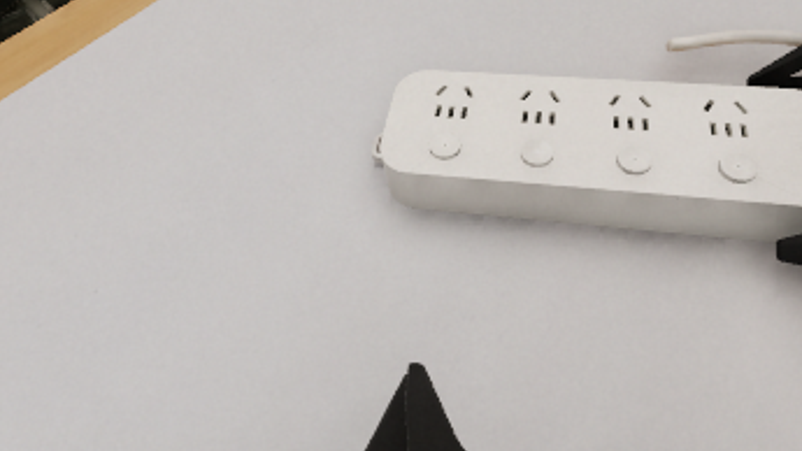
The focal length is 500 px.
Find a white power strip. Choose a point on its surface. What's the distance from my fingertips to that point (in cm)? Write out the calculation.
Where the fingertips would meet: pixel (414, 390), depth ≈ 11.2 cm
White power strip: pixel (652, 168), depth ≈ 21.6 cm
Forward = object depth - fingertip depth = 21.6 - 11.2 = 10.4 cm
Right of the fingertips ≈ 10.1 cm
Down from the fingertips ≈ -6.3 cm
Total distance = √(forward² + right² + down²) = √(10.4² + 10.1² + (-6.3)²) = 15.8 cm
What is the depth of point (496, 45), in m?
0.309
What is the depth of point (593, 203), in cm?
22.2
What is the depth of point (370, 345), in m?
0.219
